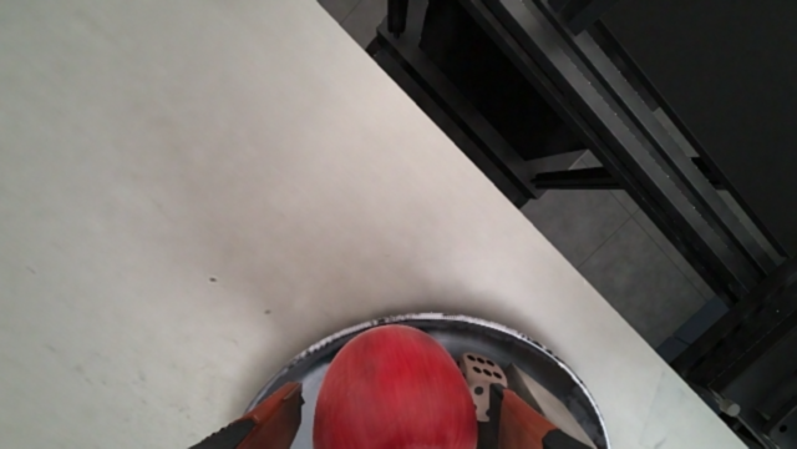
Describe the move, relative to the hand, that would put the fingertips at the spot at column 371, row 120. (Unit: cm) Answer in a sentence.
It needs 1.4 centimetres to the left, 15.7 centimetres up and 1.9 centimetres forward.
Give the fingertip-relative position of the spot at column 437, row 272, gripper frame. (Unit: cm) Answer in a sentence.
Go 2.8 centimetres to the right, 6.4 centimetres up and 3.2 centimetres forward.
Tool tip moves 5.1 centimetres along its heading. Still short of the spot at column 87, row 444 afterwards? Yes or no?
no
